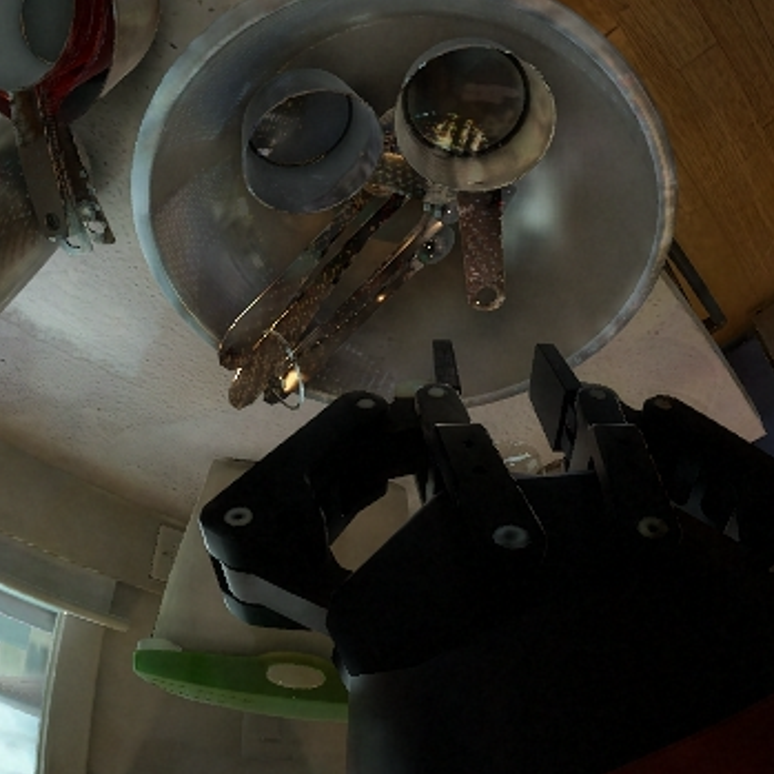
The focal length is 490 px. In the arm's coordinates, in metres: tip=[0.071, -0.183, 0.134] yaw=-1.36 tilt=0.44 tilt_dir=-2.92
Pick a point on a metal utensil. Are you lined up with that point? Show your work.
Metal utensil: at (324, 163)
Spot straight below the gripper: (479, 275)
Offset right in the picture ≈ -0.068 m
Offset up in the picture ≈ 0.035 m
Picture right, in the arm's axes = (cos(yaw), sin(yaw)) = (cos(-1.36), sin(-1.36)) = (0.209, -0.978)
Picture up, in the arm's axes = (-sin(yaw), cos(yaw)) = (0.978, 0.209)
Move = offset right · picture right + offset up · picture up = -0.068 · (0.209, -0.978) + 0.035 · (0.978, 0.209) = (0.020, 0.074) m
New position = tip + move = (0.071, -0.183) + (0.020, 0.074) = (0.091, -0.109) m
Length of the move = √(0.020² + 0.074²) = 0.077 m
Lined up (within 0.02 m)? 0.077 ≥ 0.02, so no
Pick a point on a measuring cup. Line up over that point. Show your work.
Measuring cup: at (473, 109)
Spot straight below the gripper: (479, 275)
Offset right in the picture ≈ -0.007 m
Offset up in the picture ≈ 0.065 m
Picture right, in the arm's axes = (cos(yaw), sin(yaw)) = (cos(-1.36), sin(-1.36)) = (0.209, -0.978)
Picture up, in the arm's axes = (-sin(yaw), cos(yaw)) = (0.978, 0.209)
Move = offset right · picture right + offset up · picture up = -0.007 · (0.209, -0.978) + 0.065 · (0.978, 0.209) = (0.062, 0.020) m
New position = tip + move = (0.071, -0.183) + (0.062, 0.020) = (0.133, -0.163) m
Length of the move = √(0.062² + 0.020²) = 0.065 m
Lined up to begin with (within 0.02 m)? 0.065 ≥ 0.02, so no
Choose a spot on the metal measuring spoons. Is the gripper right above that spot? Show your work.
Metal measuring spoons: at (249, 347)
Spot straight below the gripper: (479, 275)
Offset right in the picture ≈ -0.098 m
Offset up in the picture ≈ -0.022 m
Picture right, in the arm's axes = (cos(yaw), sin(yaw)) = (cos(-1.36), sin(-1.36)) = (0.209, -0.978)
Picture up, in the arm's axes = (-sin(yaw), cos(yaw)) = (0.978, 0.209)
Move = offset right · picture right + offset up · picture up = -0.098 · (0.209, -0.978) + (-0.022) · (0.978, 0.209) = (-0.042, 0.091) m
New position = tip + move = (0.071, -0.183) + (-0.042, 0.091) = (0.029, -0.092) m
Length of the move = √((-0.042)² + 0.091²) = 0.100 m
Lined up (within 0.02 m)? 0.100 ≥ 0.02, so no
